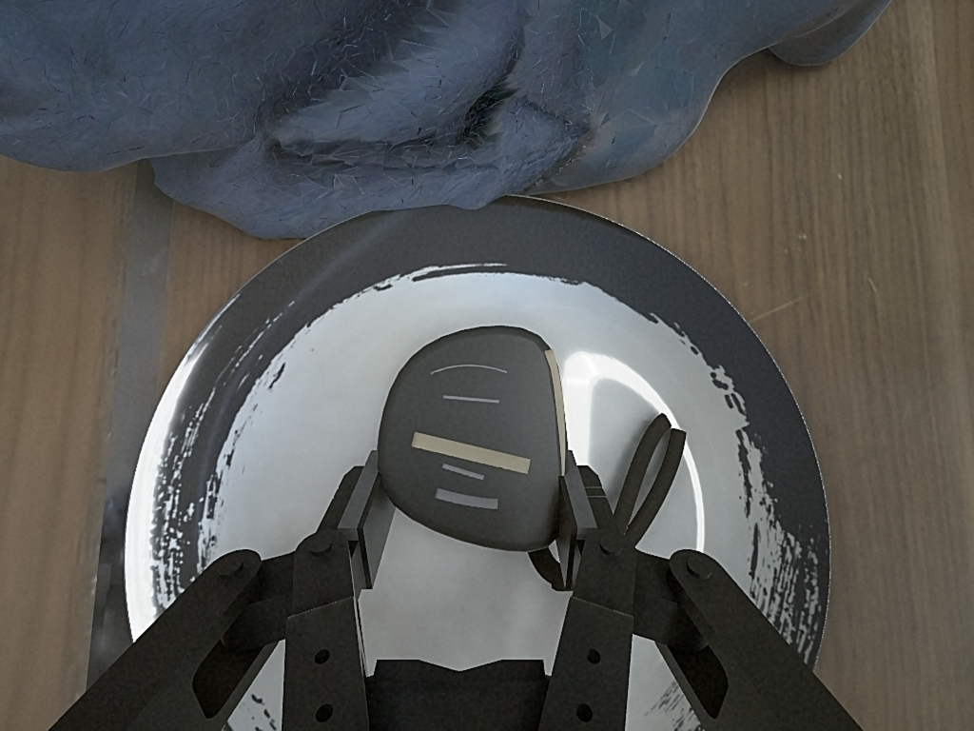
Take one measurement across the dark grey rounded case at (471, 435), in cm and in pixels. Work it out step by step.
Real size: about 6.5 cm
Endpoints: (469, 328), (475, 545)
Size in the image = sqrt((475 - 469)^2 + (545 - 328)^2) = 217 px
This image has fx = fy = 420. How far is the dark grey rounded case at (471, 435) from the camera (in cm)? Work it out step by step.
Distance from the camera = focal length * real size / size in the image = 420 * 6.5 / 217 = 12.6 cm
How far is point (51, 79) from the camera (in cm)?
8.8
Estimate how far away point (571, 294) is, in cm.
17.8
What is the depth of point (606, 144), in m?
0.15
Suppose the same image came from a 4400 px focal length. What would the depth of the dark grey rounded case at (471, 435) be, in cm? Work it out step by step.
Distance from the camera = focal length * real size / size in the image = 4400 * 6.5 / 217 = 131.8 cm
